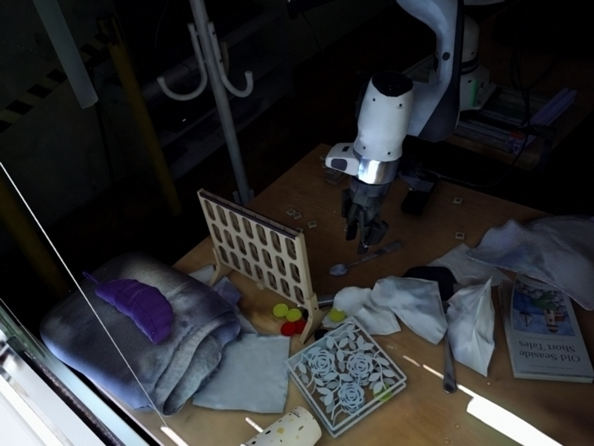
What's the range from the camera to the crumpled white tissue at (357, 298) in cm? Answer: 97.1
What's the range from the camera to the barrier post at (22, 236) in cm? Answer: 144.2
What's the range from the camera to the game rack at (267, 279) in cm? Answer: 97.8
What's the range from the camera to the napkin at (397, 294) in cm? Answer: 96.0
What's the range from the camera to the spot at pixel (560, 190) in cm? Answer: 229.4
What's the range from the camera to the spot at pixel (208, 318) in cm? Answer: 91.3
